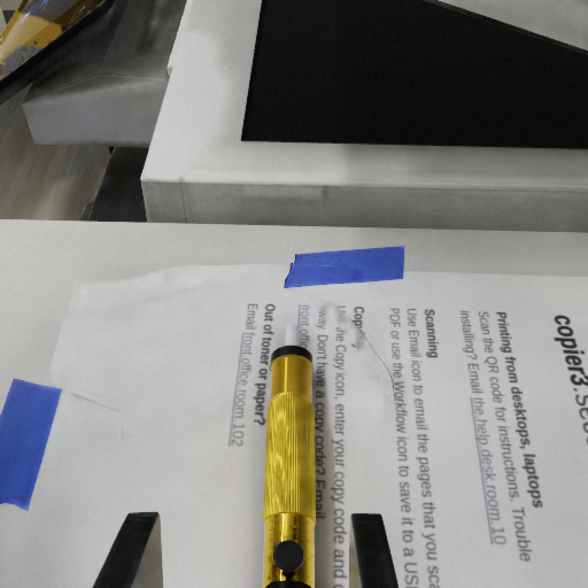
Between the point at (131, 64) and the yellow desoldering pump at (280, 531), the object deeper in the scene is the point at (131, 64).
In this image, the depth of the point at (523, 38) is roughly 49.6 cm.
From the look of it, the point at (463, 195) is 39.5 cm from the camera.
The point at (0, 255) sits 37.6 cm from the camera.
The estimated distance from the yellow desoldering pump at (280, 531) to the point at (348, 434) is 6.1 cm.
The depth at the point at (80, 364) is 32.7 cm.
The range from the camera to the point at (348, 434) is 30.2 cm.
